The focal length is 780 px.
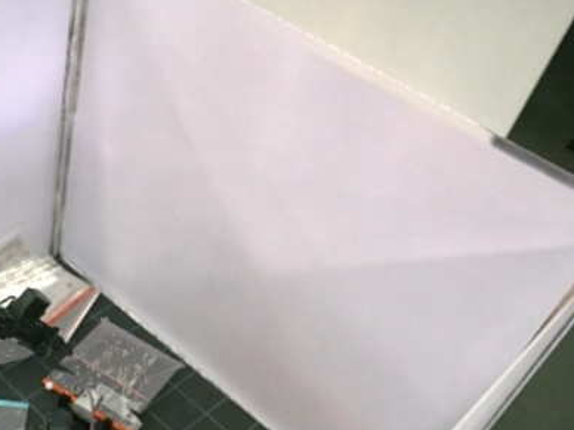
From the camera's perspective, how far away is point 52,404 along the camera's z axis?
184.3 cm

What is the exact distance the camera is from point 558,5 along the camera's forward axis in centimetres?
129.2

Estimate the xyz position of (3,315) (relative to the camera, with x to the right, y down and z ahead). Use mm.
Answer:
(-600, 212, 1583)

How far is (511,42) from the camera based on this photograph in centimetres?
134.9

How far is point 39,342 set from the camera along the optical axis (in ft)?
5.659

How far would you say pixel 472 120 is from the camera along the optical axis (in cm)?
143.2

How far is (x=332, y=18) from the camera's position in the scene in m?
1.508

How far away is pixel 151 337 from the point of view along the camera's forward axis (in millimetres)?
2105

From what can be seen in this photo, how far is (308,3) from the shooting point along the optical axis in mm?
1524

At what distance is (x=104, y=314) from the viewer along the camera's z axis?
2.122 metres
